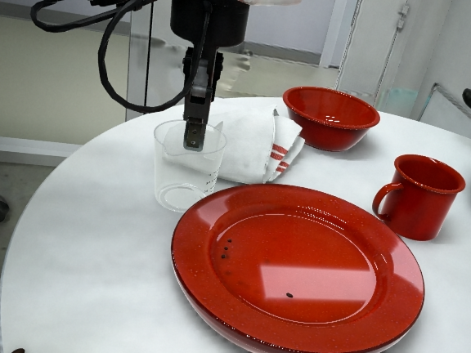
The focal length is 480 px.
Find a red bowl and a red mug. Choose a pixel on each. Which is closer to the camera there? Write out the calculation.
Red bowl: at (340, 117), depth ≈ 87.1 cm
Red mug: at (430, 203), depth ≈ 58.6 cm
Depths: 58.6 < 87.1
Closer: red mug
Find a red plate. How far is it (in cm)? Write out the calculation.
Pixel: (244, 275)
Edge pixels: (173, 268), (420, 268)
Size in the image = 420 - 173 = 247 px
Actual size ≈ 25.6 cm
Depth = focal length · actual size / size in the image = 480 · 25.6 / 247 = 49.7 cm
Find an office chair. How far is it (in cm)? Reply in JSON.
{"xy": [2, 210], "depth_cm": 154.1}
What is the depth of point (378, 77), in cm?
191.4
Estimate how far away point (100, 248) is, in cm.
48.7
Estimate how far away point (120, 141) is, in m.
0.679
